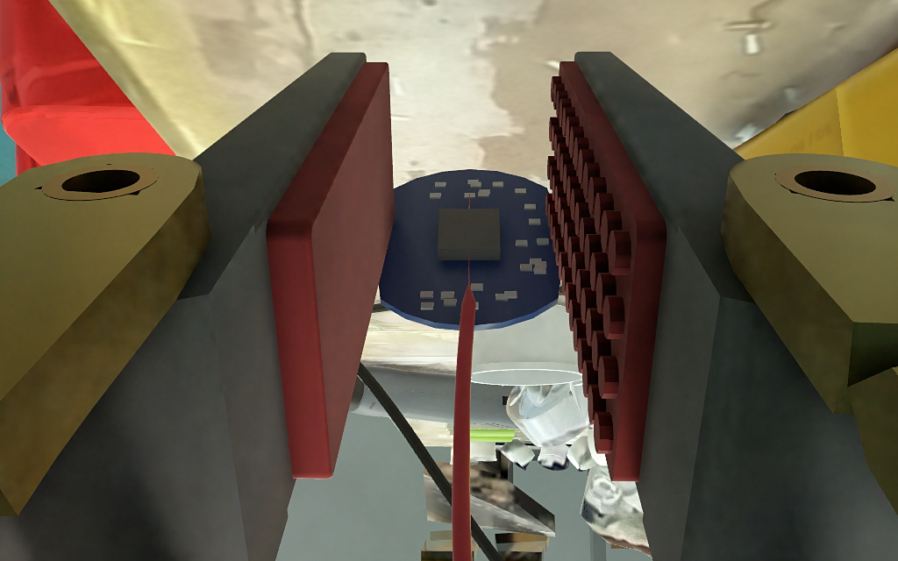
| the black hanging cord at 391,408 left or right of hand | Left. |
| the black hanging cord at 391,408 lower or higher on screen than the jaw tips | Lower. |
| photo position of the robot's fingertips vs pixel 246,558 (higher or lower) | Higher. |
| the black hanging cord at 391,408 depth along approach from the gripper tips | 7.3 inches. |
